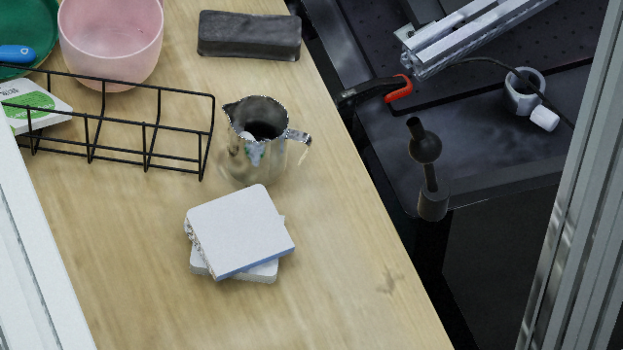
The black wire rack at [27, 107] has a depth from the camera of 2.51 m.
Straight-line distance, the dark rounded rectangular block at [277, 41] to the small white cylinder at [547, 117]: 0.34 m.
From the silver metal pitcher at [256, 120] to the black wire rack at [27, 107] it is 0.28 m.
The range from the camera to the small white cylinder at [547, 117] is 2.72 m.
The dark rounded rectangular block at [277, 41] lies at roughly 2.70 m from the camera.
